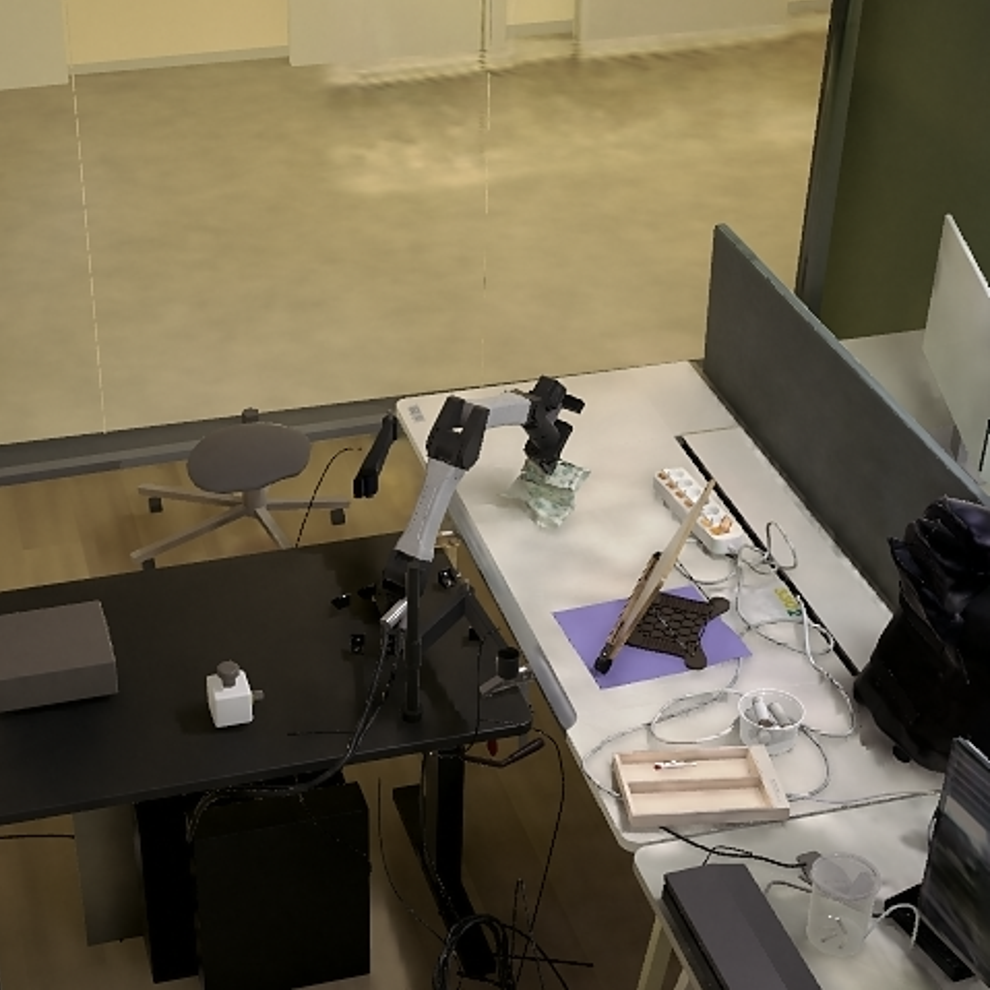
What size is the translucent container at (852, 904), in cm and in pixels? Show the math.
True size ≈ 16.7 cm
Edge pixels: (839, 956), (847, 852)
Size in the image = √((847 - 839)² + (956 - 852)²) = 104 px
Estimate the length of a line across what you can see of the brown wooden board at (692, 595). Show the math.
True size ≈ 18.3 cm
Edge pixels: (645, 570), (724, 612)
Size in the image = √((724 - 645)² + (612 - 570)²) = 89 px
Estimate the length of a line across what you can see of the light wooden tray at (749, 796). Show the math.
True size ≈ 28.6 cm
Edge pixels: (620, 790), (778, 782)
Size in the image = √((778 - 620)² + (790 - 782)²) = 158 px
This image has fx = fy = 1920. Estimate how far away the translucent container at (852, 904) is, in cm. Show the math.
Distance from the camera = focal length · true size / size in the image = 1920 · 16.7 / 104 = 308.3 cm
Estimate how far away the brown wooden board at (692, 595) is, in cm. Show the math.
Distance from the camera = focal length · true size / size in the image = 1920 · 18.3 / 89 = 394.8 cm
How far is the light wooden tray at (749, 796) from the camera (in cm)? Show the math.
Distance from the camera = focal length · true size / size in the image = 1920 · 28.6 / 158 = 347.5 cm
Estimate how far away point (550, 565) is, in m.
4.07
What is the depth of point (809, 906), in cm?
322.3
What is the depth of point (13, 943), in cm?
416.0
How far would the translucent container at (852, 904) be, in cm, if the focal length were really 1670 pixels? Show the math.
Distance from the camera = focal length · true size / size in the image = 1670 · 16.7 / 104 = 268.2 cm
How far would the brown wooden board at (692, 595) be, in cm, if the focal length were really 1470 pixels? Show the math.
Distance from the camera = focal length · true size / size in the image = 1470 · 18.3 / 89 = 302.3 cm
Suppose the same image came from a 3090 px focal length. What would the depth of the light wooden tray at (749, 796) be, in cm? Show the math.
Distance from the camera = focal length · true size / size in the image = 3090 · 28.6 / 158 = 559.3 cm
